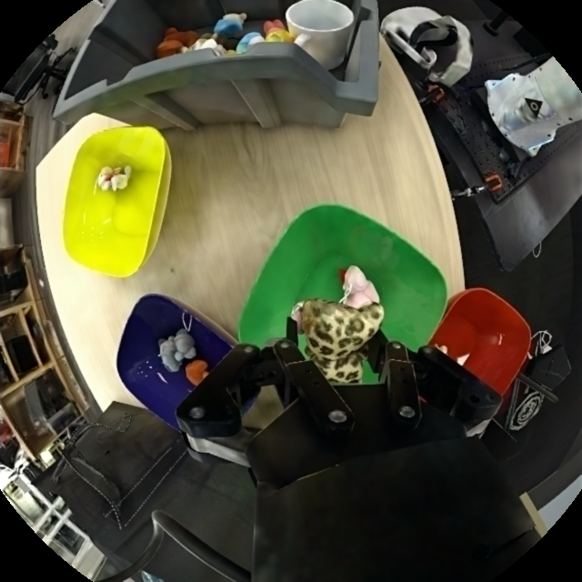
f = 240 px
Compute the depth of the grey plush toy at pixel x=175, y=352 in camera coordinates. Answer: roughly 31.6 centimeters
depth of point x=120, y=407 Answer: roughly 39.7 centimeters
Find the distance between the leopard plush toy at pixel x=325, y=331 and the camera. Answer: roughly 13.9 centimeters
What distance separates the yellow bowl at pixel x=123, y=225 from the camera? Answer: roughly 31.9 centimeters
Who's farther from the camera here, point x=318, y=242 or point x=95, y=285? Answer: point x=95, y=285
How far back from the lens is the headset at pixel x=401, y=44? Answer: roughly 25.3 centimeters
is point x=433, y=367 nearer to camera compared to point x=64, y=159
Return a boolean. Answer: true
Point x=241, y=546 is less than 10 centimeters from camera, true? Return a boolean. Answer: false
